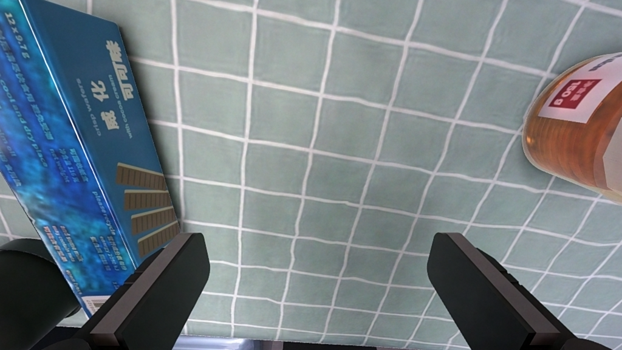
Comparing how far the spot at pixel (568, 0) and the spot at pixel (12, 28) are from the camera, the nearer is the spot at pixel (12, 28).
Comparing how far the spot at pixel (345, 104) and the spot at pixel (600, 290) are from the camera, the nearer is the spot at pixel (345, 104).
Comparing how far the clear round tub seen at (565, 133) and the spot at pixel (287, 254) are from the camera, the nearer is the clear round tub seen at (565, 133).
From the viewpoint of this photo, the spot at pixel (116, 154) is 0.128 m away.
